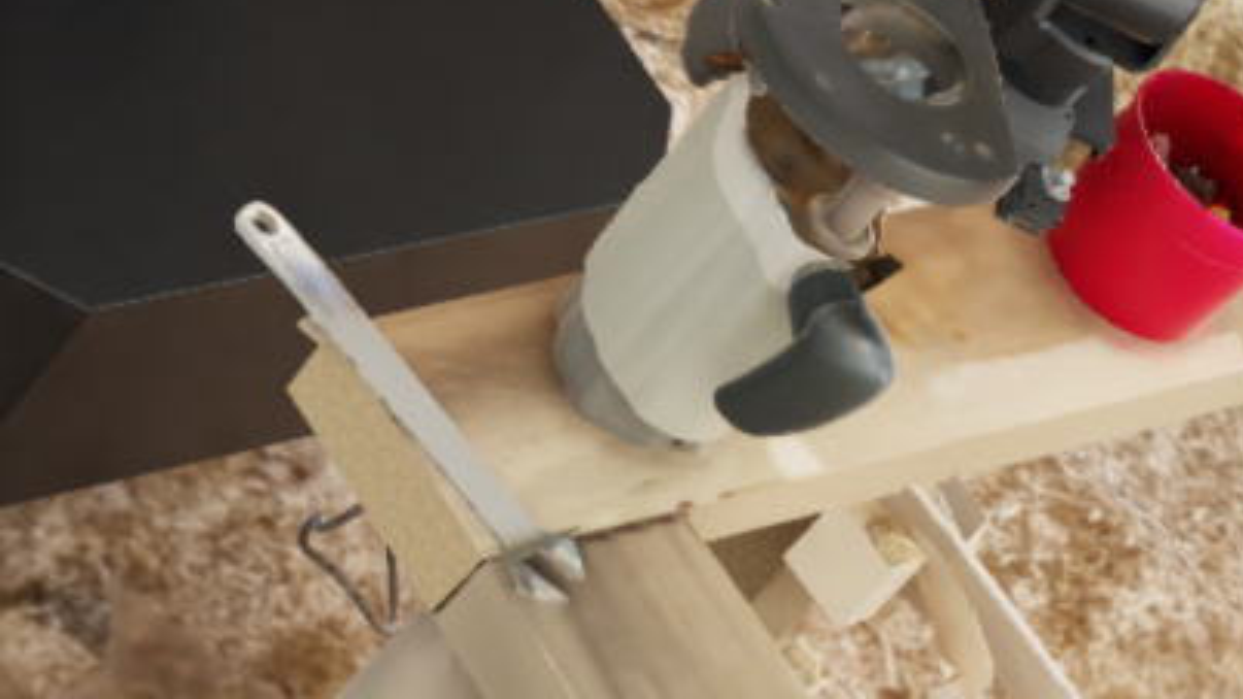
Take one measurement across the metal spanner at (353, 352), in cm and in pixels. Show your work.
Physical size ≈ 20.7 cm
Opposite edges: (235, 219), (532, 553)
Size in pixels = √((532 − 235)² + (553 − 219)²) = 447 px
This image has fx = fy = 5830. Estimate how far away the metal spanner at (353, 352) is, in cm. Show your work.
Depth = focal length × physical size ÷ size in pixels = 5830 × 20.7 ÷ 447 = 270.0 cm
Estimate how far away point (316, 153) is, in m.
3.454
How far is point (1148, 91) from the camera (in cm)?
301.5
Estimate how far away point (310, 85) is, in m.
3.491
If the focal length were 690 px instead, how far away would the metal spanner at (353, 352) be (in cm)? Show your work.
Depth = focal length × physical size ÷ size in pixels = 690 × 20.7 ÷ 447 = 32.0 cm
